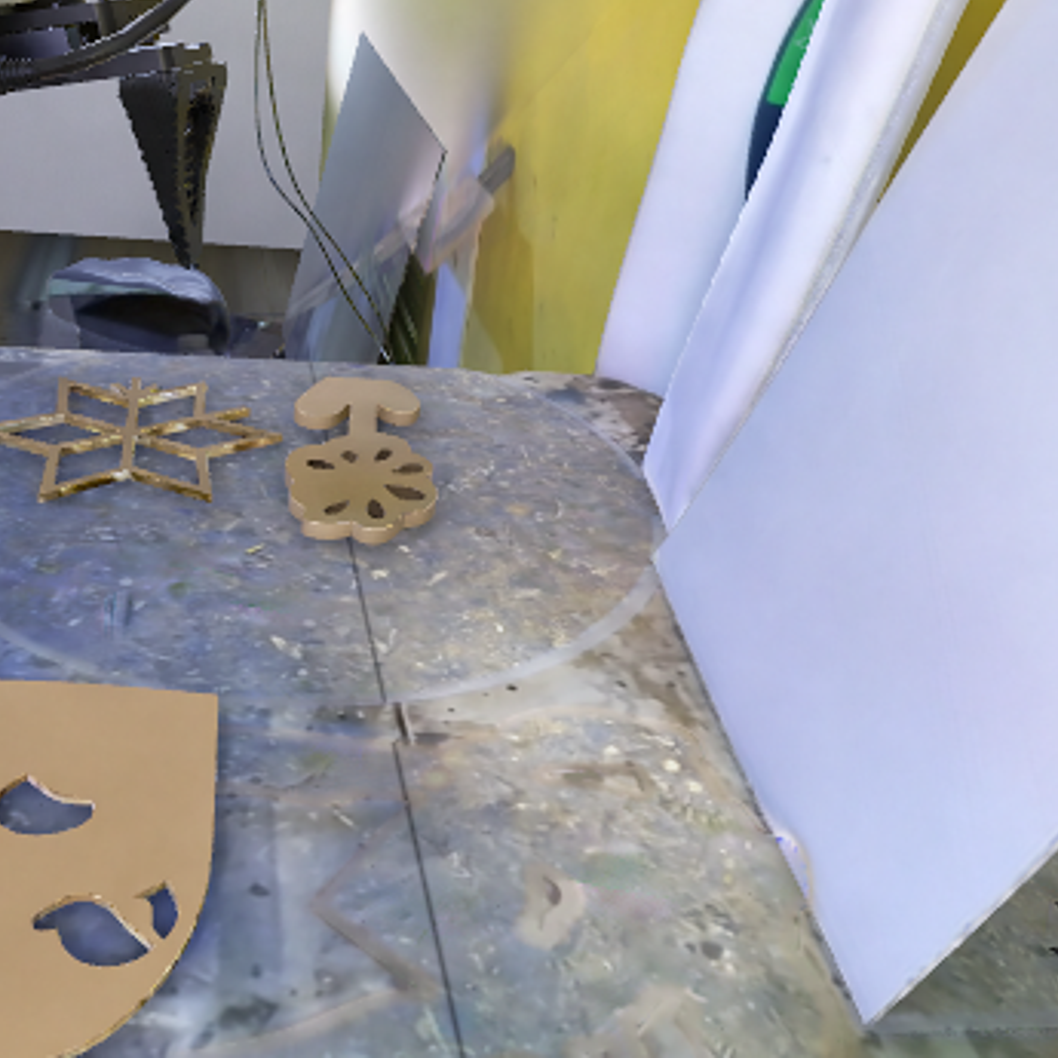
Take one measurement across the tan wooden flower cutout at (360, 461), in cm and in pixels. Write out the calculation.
Physical size ≈ 7.7 cm
Edge pixels: (285, 461), (428, 461)
Size in the image = 428 - 285 = 143 px
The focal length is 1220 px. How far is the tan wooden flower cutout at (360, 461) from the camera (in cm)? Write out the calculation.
Distance = focal length × physical size / size in the image = 1220 × 7.7 / 143 = 65.7 cm
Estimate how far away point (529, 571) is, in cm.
60.2
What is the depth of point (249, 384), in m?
0.75
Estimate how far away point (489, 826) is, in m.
0.44
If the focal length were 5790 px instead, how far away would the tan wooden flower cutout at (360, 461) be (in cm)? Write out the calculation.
Distance = focal length × physical size / size in the image = 5790 × 7.7 / 143 = 311.8 cm
